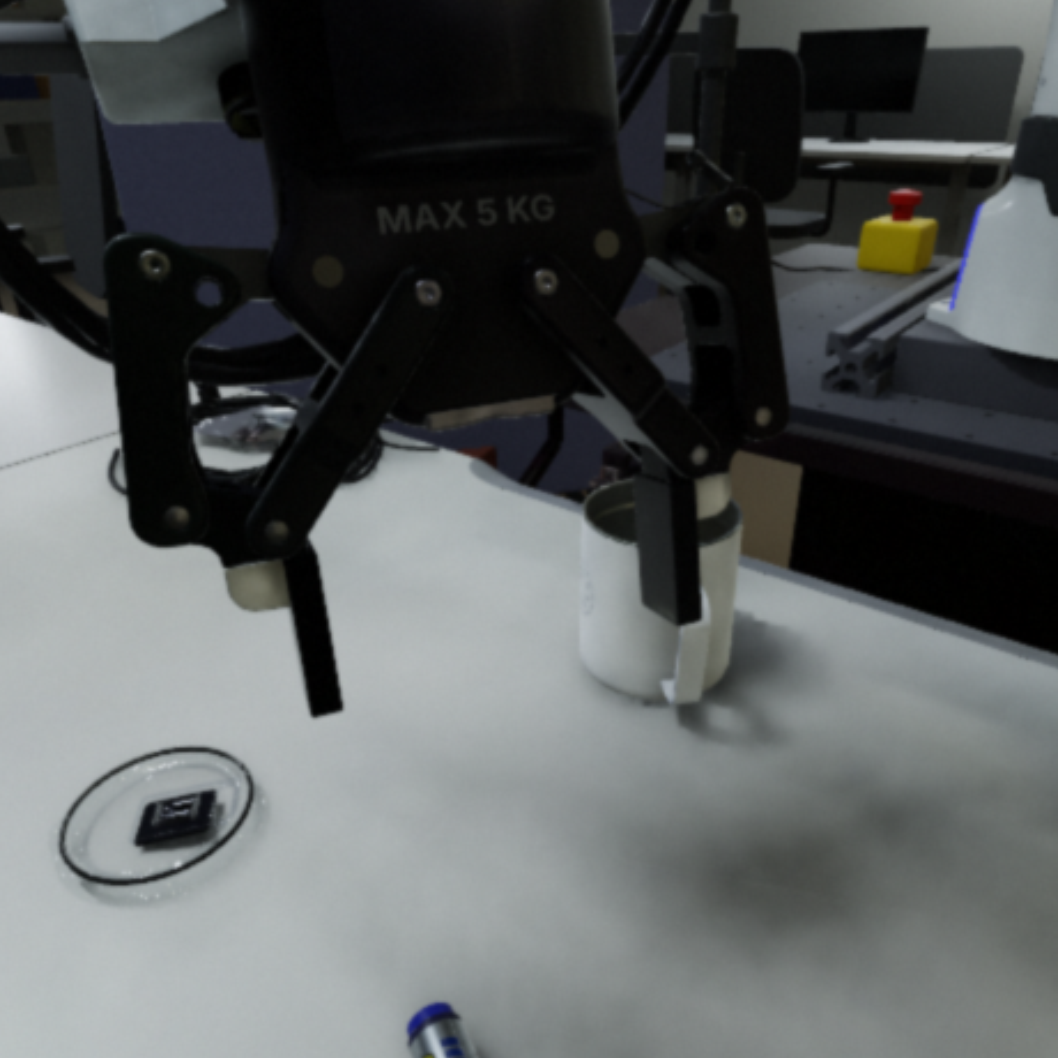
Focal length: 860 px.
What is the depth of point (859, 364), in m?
0.620
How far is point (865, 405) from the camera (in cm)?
61.4
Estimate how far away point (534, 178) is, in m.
0.181
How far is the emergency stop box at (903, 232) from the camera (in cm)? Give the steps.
Actual size ≈ 9.0 cm
Edges: (863, 226), (935, 237)
Apparent size = √((935 - 863)² + (237 - 226)²) = 73 px
Distance = focal length × actual size / apparent size = 860 × 9.0 / 73 = 106.0 cm
